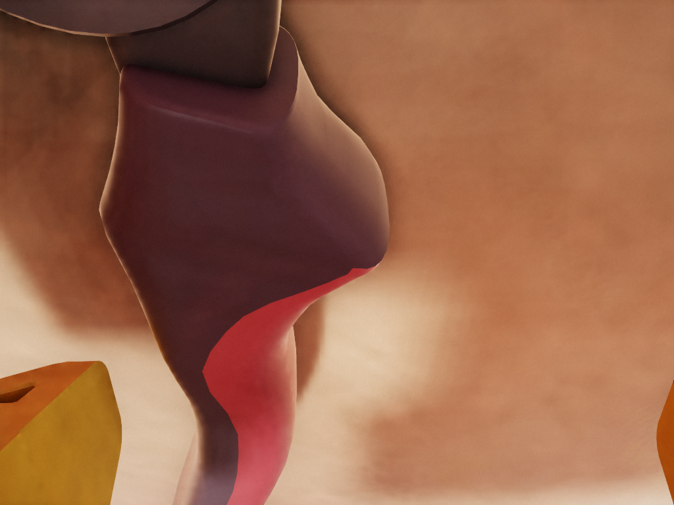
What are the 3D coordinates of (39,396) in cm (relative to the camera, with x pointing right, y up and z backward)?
(-3.1, -1.5, -6.4)

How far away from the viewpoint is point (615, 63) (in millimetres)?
64

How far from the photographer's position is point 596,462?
13.1cm

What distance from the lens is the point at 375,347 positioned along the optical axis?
3.91 inches

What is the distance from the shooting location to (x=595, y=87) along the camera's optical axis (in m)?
0.066

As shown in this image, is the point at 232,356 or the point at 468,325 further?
the point at 468,325

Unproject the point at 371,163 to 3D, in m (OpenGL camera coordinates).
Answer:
(0.004, 0.009, -0.063)

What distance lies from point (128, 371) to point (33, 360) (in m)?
0.015

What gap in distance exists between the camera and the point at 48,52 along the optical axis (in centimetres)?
6.2

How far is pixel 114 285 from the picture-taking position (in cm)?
8.7

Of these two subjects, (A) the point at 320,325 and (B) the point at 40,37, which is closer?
(B) the point at 40,37

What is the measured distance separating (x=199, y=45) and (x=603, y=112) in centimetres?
4.5

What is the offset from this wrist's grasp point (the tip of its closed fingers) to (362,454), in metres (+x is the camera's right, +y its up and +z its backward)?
(-0.002, -0.021, -0.044)

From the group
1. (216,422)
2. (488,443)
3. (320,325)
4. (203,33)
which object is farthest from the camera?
(488,443)

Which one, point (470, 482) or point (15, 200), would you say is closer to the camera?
point (15, 200)

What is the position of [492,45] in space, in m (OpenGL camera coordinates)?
(0.016, 0.021, -0.062)

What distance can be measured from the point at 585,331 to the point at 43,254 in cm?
8.0

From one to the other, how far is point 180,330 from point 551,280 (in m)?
0.054

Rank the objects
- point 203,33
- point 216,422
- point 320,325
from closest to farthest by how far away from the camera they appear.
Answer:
point 203,33, point 216,422, point 320,325

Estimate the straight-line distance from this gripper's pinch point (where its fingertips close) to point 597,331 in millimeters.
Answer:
38

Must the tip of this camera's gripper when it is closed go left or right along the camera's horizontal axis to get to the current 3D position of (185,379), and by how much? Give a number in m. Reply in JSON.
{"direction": "left", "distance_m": 0.023}

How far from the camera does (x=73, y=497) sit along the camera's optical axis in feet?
0.223

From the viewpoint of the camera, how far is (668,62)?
0.210ft

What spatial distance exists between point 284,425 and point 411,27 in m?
0.050

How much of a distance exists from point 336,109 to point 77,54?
0.088ft

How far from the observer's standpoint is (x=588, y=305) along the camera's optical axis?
0.093 m

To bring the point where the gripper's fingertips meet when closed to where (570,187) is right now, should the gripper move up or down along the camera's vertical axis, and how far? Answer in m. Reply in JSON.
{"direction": "up", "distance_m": 0.028}
